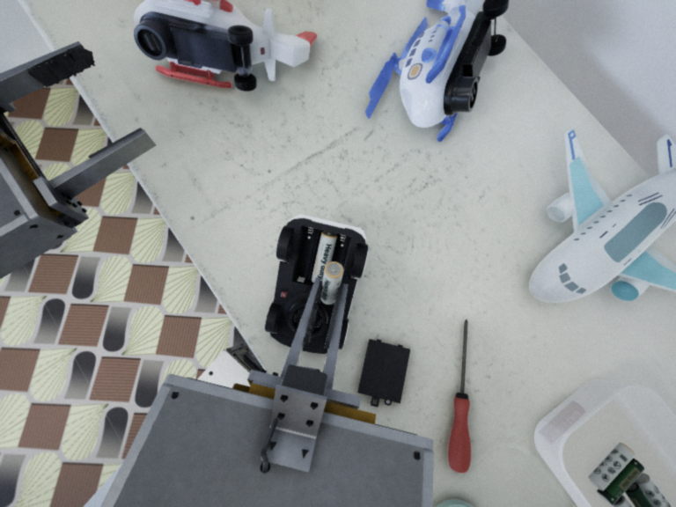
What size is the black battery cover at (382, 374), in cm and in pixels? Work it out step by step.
True size ≈ 6.3 cm
Edges: (376, 407), (389, 344)
Size in pixels = √((389 - 376)² + (407 - 344)²) = 64 px
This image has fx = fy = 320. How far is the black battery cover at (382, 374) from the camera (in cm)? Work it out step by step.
Depth = focal length · true size / size in pixels = 320 · 6.3 / 64 = 31.5 cm
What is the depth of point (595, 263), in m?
0.293
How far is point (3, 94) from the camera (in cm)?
28.0
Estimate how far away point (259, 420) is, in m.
0.186
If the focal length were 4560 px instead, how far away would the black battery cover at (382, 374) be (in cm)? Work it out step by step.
Depth = focal length · true size / size in pixels = 4560 · 6.3 / 64 = 448.9 cm
